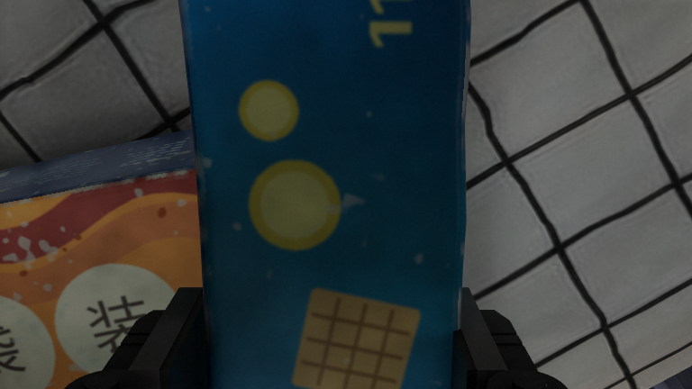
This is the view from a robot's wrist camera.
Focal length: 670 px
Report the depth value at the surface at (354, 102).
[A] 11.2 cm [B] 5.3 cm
[A] 11.2 cm

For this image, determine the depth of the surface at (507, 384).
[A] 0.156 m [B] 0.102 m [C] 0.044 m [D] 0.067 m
[B] 0.102 m

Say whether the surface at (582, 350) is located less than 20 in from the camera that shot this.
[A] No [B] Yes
[B] Yes

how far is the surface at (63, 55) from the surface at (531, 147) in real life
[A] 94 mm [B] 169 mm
[B] 169 mm

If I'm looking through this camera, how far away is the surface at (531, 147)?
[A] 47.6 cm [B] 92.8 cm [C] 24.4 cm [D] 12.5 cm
[C] 24.4 cm

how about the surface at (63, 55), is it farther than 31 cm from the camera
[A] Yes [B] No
[B] No

